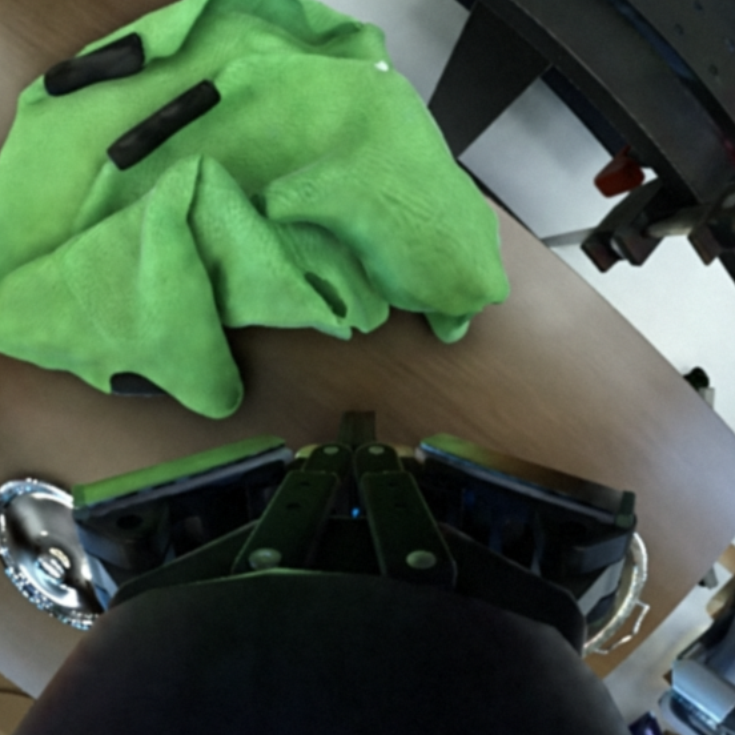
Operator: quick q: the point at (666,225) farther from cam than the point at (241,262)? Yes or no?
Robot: Yes.
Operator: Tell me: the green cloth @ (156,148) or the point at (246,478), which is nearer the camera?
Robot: point at (246,478)
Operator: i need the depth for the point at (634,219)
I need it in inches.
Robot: 8.2
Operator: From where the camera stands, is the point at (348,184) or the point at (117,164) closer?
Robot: point at (348,184)
